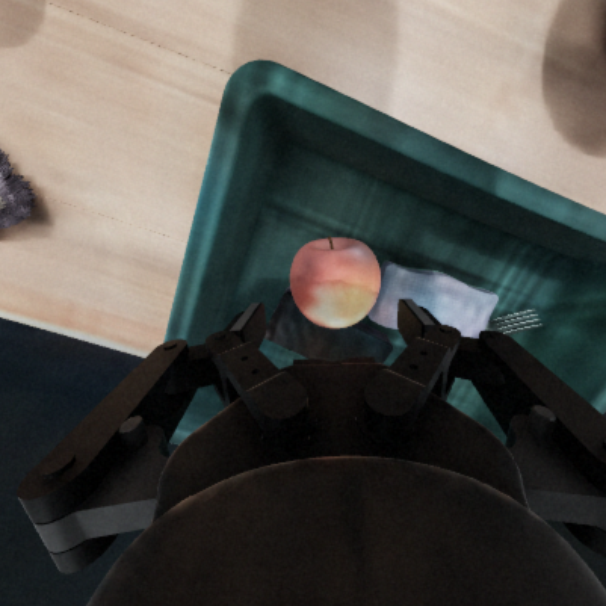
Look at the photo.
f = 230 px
(1) What distance separates the spot at (585, 328) from the camera? No need to be exact.
Solution: 18 centimeters
(2) depth of the round fruit at (342, 265)
No need to be exact.
Solution: 15 centimeters
(3) Work out how far the round fruit at (342, 265) is from the spot at (306, 61). No need to be exact.
Solution: 17 centimeters
(4) Give the range difference of the spot at (185, 118) relative to the spot at (348, 432). No need to be exact.
Solution: 13 centimeters
(5) Does the spot at (44, 18) fall at a range of less than 10 centimeters from the camera? Return a boolean.
Solution: False
(6) In three-dimensional space, how far apart are the spot at (585, 328) and the spot at (44, 18)? No need to be exact.
Solution: 51 centimeters
